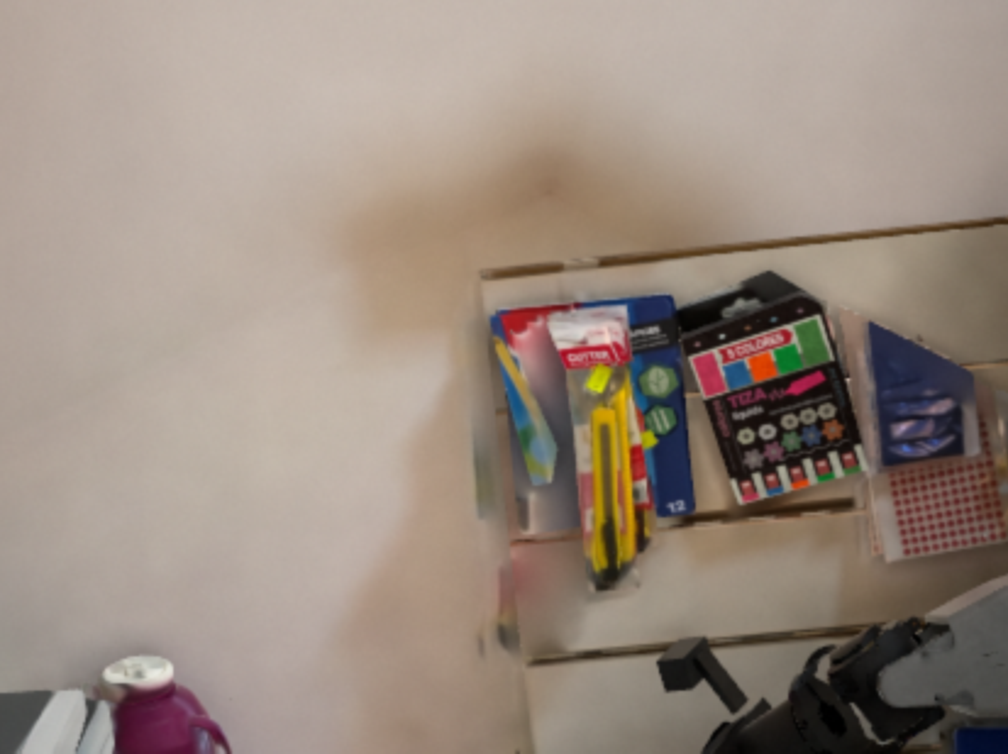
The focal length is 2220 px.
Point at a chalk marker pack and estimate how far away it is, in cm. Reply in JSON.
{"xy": [760, 386], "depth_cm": 161.1}
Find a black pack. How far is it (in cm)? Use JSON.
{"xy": [760, 286], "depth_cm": 161.4}
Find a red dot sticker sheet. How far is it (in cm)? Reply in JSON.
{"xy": [918, 494], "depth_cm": 163.7}
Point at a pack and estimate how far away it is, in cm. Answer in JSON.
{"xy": [528, 420], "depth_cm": 161.7}
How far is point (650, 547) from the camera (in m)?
1.623
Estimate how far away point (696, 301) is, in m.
1.620
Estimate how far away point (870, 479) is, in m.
1.641
